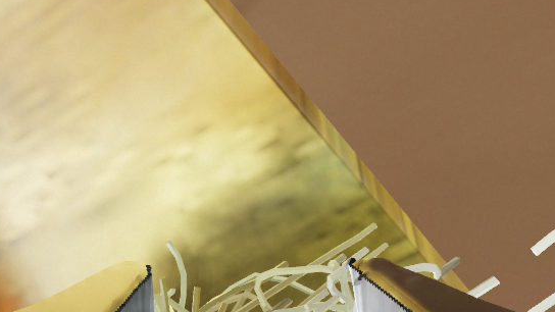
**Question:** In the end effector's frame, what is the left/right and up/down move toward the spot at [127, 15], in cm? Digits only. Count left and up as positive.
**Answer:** (3.1, 1.2)

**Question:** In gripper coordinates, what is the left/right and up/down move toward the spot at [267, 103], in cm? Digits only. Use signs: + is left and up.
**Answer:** (-0.7, -1.5)

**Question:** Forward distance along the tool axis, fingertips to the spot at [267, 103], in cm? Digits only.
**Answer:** 13.2

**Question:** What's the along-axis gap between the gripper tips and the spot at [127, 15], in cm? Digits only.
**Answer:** 12.4

